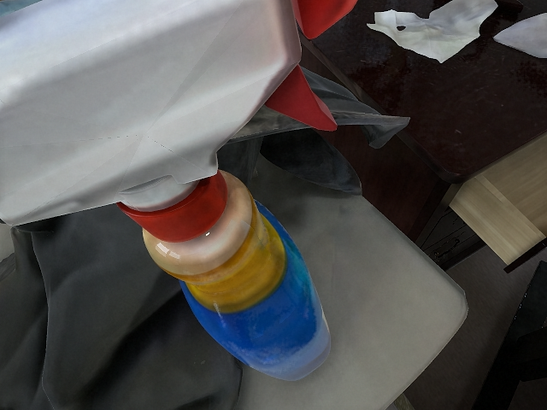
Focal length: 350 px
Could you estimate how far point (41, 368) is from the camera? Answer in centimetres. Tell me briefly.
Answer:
Roughly 23.7 cm from the viewpoint.
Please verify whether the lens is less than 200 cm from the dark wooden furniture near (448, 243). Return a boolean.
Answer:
true
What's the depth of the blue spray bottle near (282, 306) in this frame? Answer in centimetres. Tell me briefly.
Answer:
Roughly 15.7 cm from the viewpoint.
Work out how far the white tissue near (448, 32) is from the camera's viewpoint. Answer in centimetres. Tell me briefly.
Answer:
56.2 cm or so.
